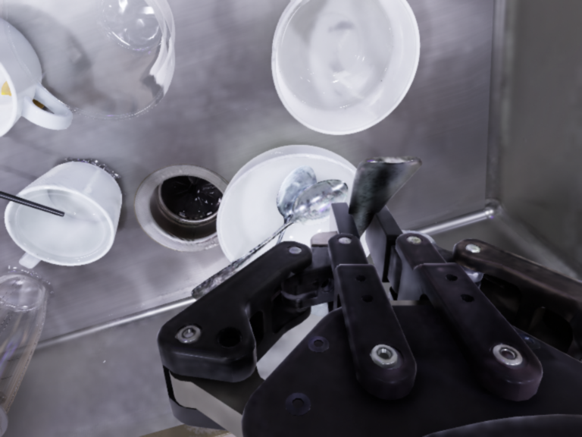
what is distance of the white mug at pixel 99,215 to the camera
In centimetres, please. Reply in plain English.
By my estimate, the white mug at pixel 99,215 is 32.3 centimeters from the camera.
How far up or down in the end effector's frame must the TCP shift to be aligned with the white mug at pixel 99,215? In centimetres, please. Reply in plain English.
In the gripper's frame, the vertical correction needed to align with the white mug at pixel 99,215 is 5.9 centimeters down.
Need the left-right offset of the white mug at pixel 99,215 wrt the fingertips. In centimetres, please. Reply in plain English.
The sideways correction needed to align the end effector with the white mug at pixel 99,215 is 20.7 centimeters to the left.
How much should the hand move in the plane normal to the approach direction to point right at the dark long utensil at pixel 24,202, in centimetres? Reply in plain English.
To line the gripper up with the dark long utensil at pixel 24,202 in its own frame, it should move 25.5 centimeters to the left and 3.9 centimeters down.
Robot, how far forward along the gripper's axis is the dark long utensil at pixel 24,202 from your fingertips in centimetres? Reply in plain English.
The dark long utensil at pixel 24,202 lies ahead of the gripper tips, along the gripper axis, by 12.0 centimeters.
